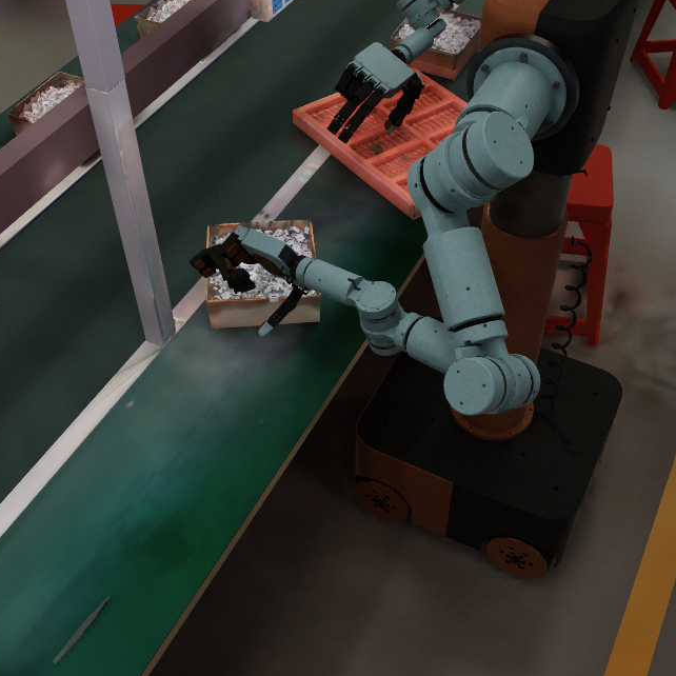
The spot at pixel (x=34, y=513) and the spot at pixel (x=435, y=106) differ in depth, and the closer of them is the spot at pixel (x=34, y=513).
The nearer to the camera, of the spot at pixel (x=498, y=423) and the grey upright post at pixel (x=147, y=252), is the grey upright post at pixel (x=147, y=252).
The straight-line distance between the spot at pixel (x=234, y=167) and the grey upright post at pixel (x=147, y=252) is fifty-nine centimetres.
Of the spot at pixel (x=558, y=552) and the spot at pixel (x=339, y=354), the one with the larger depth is the spot at pixel (x=558, y=552).
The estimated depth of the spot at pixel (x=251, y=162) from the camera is two hundred four centimetres.
